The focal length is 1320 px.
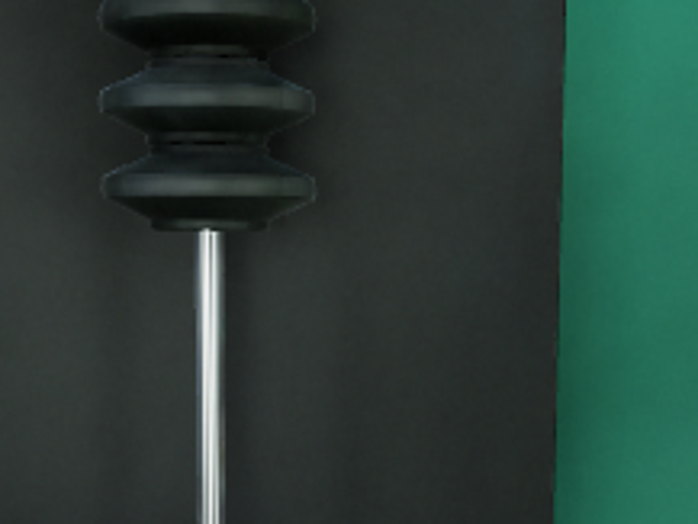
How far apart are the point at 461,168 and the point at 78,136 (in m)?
0.062

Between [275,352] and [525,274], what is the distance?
1.69 inches

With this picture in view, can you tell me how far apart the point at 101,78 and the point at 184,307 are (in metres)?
0.039

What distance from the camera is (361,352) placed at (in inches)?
8.53

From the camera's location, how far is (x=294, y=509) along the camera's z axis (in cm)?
21.7

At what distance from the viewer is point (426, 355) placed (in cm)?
21.7

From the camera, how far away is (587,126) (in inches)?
13.15

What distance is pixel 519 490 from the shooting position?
21.9 cm

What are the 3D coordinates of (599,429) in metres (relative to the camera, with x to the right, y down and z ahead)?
(0.064, 0.043, 0.336)

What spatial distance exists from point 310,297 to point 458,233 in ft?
0.086

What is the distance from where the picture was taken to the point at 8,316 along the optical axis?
213 millimetres

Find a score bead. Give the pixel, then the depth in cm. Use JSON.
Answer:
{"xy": [210, 91], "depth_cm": 17.9}

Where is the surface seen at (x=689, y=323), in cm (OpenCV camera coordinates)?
(8.6, 1.6, 33.7)

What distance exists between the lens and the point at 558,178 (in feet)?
0.714

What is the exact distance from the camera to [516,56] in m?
0.217
